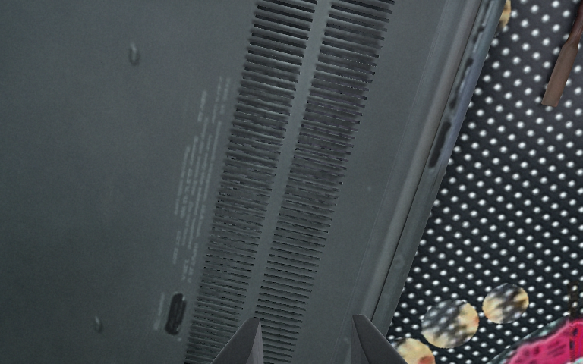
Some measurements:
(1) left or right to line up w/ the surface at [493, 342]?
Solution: right
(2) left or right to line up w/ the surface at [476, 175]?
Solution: right
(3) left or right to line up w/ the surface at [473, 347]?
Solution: right
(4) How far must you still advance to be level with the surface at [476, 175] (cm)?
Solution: 10.3
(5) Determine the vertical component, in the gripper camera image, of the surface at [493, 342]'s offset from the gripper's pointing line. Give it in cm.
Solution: 9.0 down
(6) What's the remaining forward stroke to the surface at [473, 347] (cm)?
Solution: 9.3
